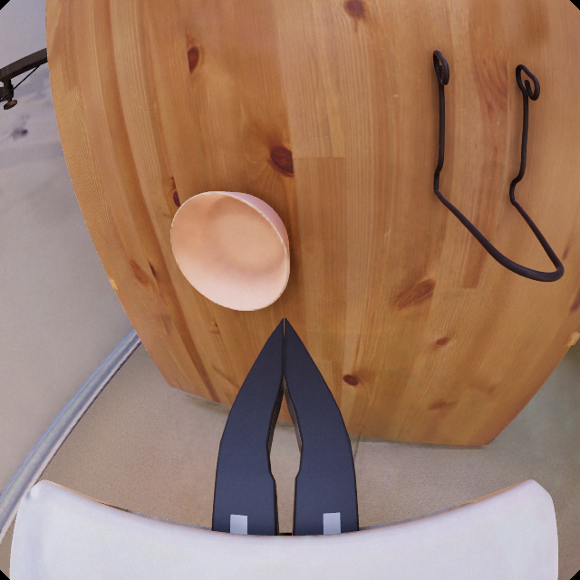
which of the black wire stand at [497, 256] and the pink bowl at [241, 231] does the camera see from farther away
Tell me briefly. The pink bowl, I'd say.
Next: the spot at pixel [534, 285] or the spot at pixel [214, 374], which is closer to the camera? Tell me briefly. The spot at pixel [534, 285] is nearer the lens.
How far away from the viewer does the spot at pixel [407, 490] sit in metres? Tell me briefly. Roughly 0.398 m from the viewpoint.
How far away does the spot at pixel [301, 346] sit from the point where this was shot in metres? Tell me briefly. 0.118 m from the camera.
